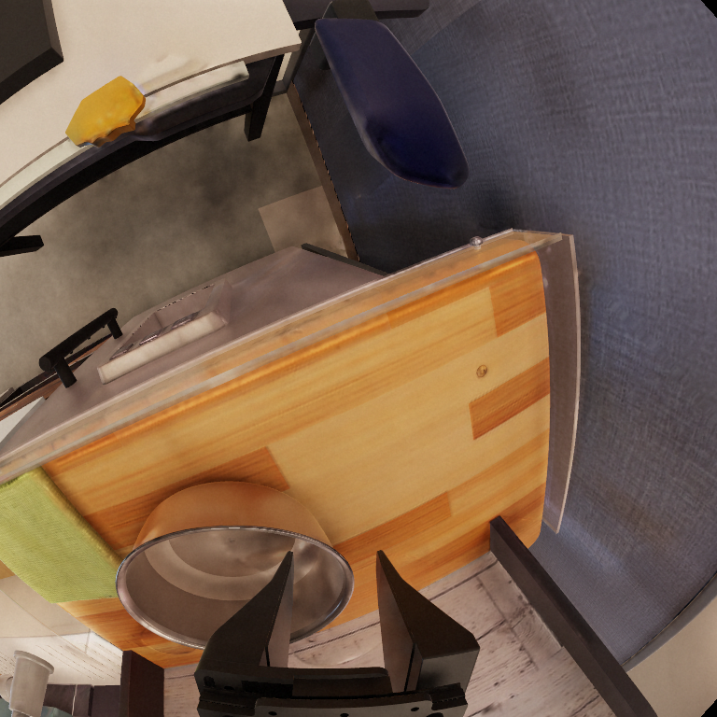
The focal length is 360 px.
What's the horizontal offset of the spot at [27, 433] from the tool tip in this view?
Roughly 8.7in left for the spot at [27, 433].
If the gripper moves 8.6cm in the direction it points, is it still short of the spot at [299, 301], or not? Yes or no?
no
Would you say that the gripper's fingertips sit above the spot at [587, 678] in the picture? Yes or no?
Yes.
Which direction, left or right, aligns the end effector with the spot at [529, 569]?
Right for the spot at [529, 569].
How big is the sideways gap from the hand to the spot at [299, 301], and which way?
Approximately 0.8in left.
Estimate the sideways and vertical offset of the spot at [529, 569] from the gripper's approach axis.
The gripper should go 5.4in right and 1.7in down.
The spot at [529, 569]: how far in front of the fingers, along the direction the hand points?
Something like 1.2in.
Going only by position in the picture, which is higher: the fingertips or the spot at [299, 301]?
In the picture, the spot at [299, 301] appears higher than the fingertips.
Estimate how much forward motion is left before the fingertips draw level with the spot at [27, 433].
1.3in along the approach axis.
